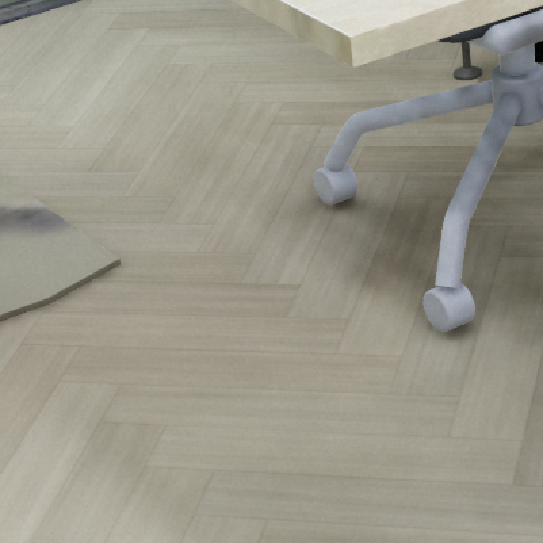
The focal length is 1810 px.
sensor-to-pixel (526, 470) distance (metres) ... 2.16
distance between pixel (363, 335) and pixel (278, 392) (metres) ... 0.17
pixel (76, 294) distance from pixel (526, 470) (metres) ... 0.81
